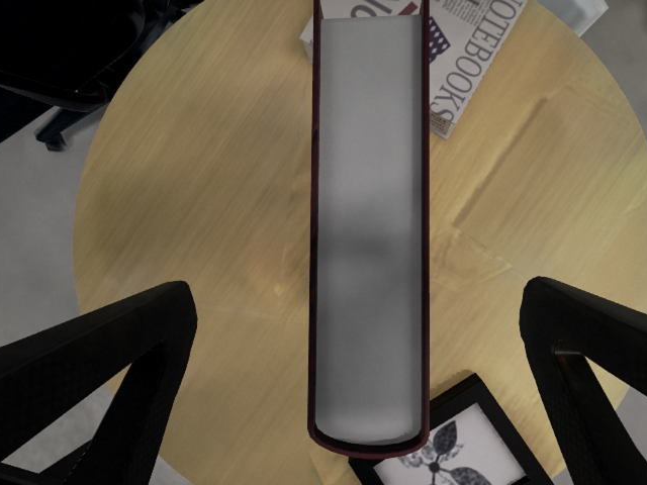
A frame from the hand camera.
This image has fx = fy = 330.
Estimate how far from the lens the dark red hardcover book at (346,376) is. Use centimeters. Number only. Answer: 11.8
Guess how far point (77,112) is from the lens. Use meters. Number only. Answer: 1.078
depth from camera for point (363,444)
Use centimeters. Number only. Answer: 11.6
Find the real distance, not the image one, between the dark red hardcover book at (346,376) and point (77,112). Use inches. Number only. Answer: 51.5
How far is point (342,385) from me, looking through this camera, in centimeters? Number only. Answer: 11.8
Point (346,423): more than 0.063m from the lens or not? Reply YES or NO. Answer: YES
